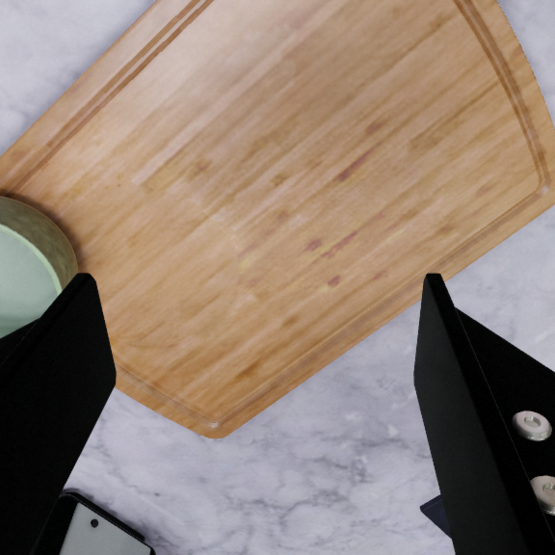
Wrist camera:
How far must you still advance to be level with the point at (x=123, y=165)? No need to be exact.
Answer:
30 centimetres
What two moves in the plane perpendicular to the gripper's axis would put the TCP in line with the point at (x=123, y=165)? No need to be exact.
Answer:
left by 13 centimetres; down by 6 centimetres
